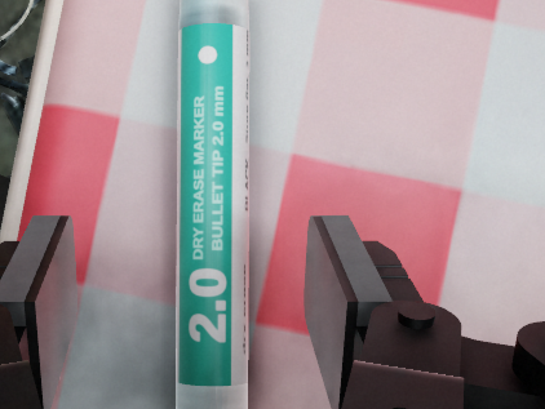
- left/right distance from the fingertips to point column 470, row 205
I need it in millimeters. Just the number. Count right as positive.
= +66
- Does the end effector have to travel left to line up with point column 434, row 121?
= no
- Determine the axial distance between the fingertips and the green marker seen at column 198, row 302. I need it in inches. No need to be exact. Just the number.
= 1
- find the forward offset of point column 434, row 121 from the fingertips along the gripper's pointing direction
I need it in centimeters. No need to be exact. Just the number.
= 5
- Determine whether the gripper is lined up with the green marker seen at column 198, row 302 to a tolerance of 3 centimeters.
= yes
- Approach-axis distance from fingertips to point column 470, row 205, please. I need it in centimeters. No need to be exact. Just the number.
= 5
